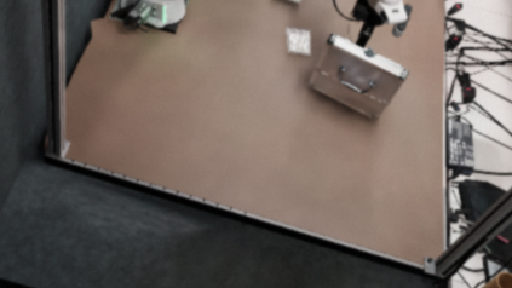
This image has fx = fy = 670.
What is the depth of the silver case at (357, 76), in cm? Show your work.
Physical span ≈ 24.6 cm
Opposite edges: (319, 57), (394, 95)
Span in the image = √((394 − 319)² + (95 − 57)²) = 84 px
Depth = focal length × physical span / span in the image = 670 × 24.6 / 84 = 196.2 cm
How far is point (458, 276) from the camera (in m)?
1.863
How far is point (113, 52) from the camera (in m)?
2.174
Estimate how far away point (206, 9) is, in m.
2.359
